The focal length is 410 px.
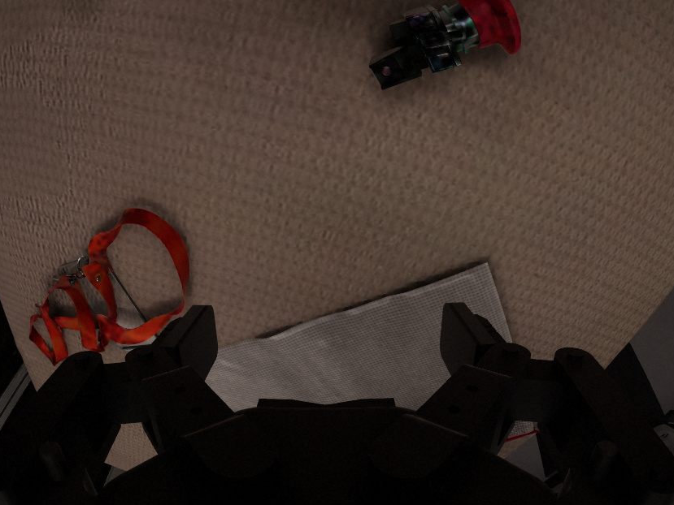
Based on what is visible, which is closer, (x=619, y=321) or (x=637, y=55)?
(x=637, y=55)

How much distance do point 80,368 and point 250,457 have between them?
6.5cm

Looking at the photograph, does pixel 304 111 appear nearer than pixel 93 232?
Yes

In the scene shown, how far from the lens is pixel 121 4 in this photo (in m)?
0.178

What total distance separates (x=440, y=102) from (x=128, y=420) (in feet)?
0.660

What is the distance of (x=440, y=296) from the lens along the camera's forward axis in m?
0.271

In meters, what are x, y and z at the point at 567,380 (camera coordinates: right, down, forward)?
(0.059, 0.032, 0.089)

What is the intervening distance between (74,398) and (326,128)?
182 mm

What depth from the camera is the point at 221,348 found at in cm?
32.8

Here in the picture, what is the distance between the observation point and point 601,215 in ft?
0.762

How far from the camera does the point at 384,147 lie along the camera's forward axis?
0.726 feet

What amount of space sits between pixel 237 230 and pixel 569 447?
0.226m

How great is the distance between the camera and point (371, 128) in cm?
21.6

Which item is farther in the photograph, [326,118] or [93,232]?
[93,232]

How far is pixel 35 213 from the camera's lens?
26.5 centimetres

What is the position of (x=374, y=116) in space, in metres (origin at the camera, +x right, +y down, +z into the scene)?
(0.021, -0.073, 0.211)

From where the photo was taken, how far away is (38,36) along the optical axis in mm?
186

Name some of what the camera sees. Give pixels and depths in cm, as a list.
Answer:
- red push button switch (492,9): 14.7 cm
- orange lanyard (80,274): 28.2 cm
